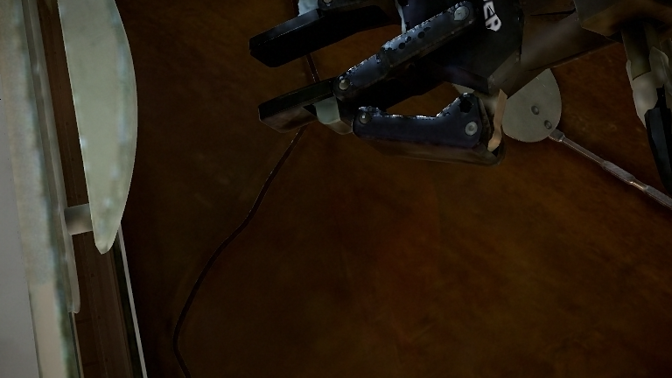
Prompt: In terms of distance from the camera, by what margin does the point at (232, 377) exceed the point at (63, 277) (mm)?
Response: About 190 millimeters.

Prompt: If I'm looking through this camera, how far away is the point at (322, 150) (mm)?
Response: 604 millimeters.

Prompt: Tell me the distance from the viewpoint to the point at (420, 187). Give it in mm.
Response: I'd say 598 millimeters.

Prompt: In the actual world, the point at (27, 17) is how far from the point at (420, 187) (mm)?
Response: Just about 264 millimeters.

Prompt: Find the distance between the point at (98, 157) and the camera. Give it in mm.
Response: About 382 millimeters from the camera.

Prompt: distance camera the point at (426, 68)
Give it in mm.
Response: About 438 millimeters.

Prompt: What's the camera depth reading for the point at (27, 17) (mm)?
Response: 401 millimeters, roughly.

